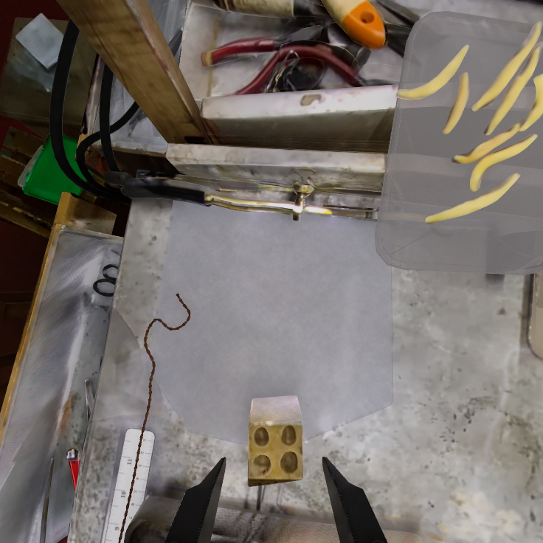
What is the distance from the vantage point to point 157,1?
0.44 meters

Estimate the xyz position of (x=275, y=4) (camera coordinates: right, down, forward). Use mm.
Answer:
(4, -235, 204)

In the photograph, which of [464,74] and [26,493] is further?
[26,493]

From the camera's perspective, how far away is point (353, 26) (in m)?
0.19

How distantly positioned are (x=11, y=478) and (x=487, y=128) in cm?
72.3

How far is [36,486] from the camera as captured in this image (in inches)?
16.29

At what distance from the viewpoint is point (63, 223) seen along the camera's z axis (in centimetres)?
38.1

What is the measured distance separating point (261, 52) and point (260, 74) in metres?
0.03

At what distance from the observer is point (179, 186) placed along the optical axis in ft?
0.63

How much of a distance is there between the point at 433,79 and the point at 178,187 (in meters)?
0.20

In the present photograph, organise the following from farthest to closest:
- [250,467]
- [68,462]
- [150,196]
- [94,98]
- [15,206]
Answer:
[15,206] > [68,462] > [94,98] > [150,196] > [250,467]

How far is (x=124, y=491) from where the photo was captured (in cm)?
19.1

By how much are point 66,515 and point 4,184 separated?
2.641 ft

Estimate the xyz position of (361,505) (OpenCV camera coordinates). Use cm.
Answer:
(4.1, 10.7, 10.7)

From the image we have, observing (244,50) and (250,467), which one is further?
(244,50)

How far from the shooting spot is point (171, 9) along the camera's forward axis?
1.453 feet

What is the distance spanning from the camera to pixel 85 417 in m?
0.43
